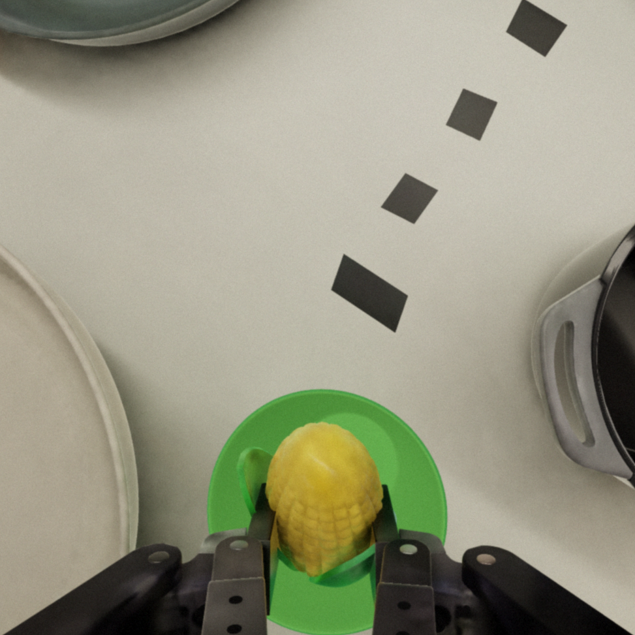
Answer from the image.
In this photo, of pixel (408, 368) and the toy corn at (318, 526), the one closer to the camera is the toy corn at (318, 526).
In this photo, of pixel (560, 312) and pixel (103, 524), the one closer to the camera is pixel (560, 312).
From where the picture was taken, pixel (471, 197) is about 25.5 centimeters away.
The depth of pixel (489, 30) is 25.9 centimeters.
